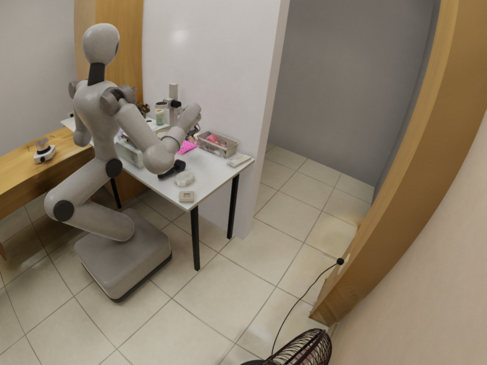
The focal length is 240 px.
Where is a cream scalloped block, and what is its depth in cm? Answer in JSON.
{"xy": [182, 181], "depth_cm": 113.2}
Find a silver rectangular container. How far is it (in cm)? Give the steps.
Pixel: (220, 138)
Edges: (197, 137), (236, 151)
Size in pixels = √((236 - 197)² + (151 - 137)²) = 41 px
Real size ≈ 26.3 cm
Distance = focal length × real size / size in pixels = 240 × 26.3 / 41 = 154.0 cm
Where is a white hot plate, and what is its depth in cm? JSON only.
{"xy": [37, 157], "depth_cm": 112.3}
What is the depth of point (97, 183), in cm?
102.3
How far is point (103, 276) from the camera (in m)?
1.153
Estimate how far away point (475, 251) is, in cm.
34.6
